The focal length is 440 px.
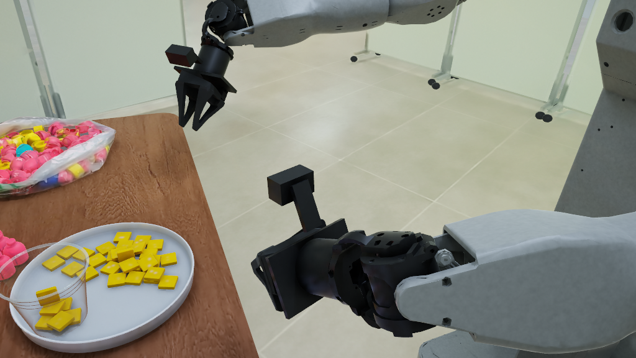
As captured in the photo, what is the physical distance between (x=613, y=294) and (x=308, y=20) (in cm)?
69.5

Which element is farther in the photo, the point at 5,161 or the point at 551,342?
the point at 5,161

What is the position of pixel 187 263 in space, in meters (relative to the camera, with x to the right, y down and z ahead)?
(-0.196, 0.126, 0.660)

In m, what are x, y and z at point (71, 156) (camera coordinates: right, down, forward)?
(-0.472, -0.043, 0.845)

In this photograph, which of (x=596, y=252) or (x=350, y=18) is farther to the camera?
(x=350, y=18)

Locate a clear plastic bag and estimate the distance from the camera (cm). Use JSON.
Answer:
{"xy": [94, 153], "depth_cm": 89.7}

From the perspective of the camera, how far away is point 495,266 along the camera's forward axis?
1.014ft

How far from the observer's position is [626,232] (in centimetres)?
32.6

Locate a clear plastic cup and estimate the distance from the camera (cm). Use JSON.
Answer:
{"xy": [48, 271], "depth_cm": 56.6}

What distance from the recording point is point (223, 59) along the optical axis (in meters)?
0.819

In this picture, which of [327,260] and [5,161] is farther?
[5,161]

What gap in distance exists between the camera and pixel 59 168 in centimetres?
83.8

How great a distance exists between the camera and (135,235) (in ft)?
2.328

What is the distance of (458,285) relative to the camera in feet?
1.021

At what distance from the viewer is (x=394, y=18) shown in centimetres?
91.2

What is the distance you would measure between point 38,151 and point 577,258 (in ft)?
3.222

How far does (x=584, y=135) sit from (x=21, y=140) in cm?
111.0

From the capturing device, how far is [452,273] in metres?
0.311

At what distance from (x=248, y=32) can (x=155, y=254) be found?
1.435 feet
